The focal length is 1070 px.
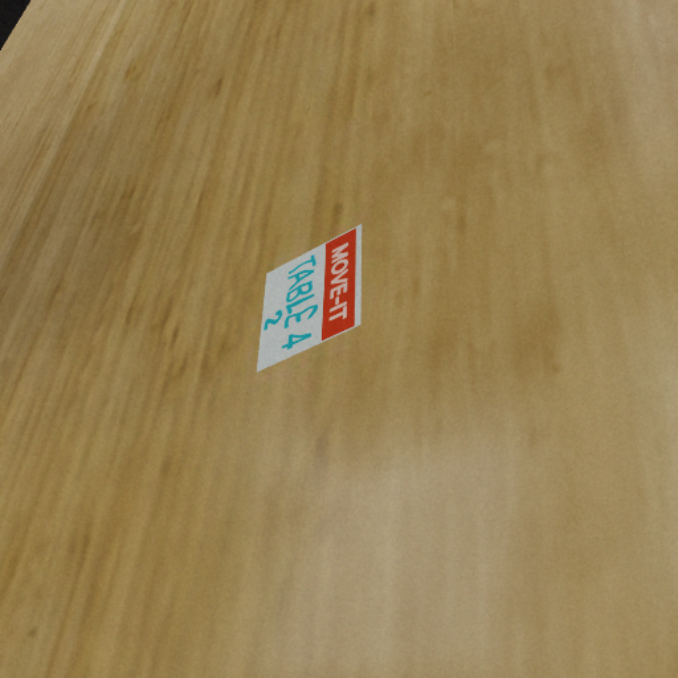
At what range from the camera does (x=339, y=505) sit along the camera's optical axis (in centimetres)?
27.5

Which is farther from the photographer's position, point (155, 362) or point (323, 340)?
point (155, 362)

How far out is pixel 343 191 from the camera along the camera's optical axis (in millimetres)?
384

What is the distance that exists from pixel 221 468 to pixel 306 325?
55mm

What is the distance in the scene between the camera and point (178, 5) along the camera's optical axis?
65.6 centimetres

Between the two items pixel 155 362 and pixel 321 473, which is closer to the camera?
pixel 321 473

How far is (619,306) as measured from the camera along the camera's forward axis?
0.27 metres

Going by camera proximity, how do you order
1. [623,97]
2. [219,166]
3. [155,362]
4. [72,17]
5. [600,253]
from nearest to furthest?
[600,253], [623,97], [155,362], [219,166], [72,17]

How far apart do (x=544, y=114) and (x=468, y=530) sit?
157mm

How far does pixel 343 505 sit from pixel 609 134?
0.14 metres

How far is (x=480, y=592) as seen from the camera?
231 mm

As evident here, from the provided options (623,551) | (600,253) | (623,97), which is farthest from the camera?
(623,97)

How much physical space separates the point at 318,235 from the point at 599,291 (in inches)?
4.96

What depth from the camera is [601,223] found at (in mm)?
292

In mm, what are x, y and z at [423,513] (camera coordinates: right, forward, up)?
(20, 257, -42)

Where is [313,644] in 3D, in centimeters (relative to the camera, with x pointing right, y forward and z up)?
(-0.6, 24.8, -7.1)

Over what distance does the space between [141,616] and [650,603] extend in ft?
0.47

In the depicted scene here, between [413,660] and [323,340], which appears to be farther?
[323,340]

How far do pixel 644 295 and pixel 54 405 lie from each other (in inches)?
8.95

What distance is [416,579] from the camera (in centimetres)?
24.4

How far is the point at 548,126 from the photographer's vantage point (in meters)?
0.34

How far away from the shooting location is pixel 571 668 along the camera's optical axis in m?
0.21

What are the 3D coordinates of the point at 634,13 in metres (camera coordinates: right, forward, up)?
(0.098, 0.354, 0.107)
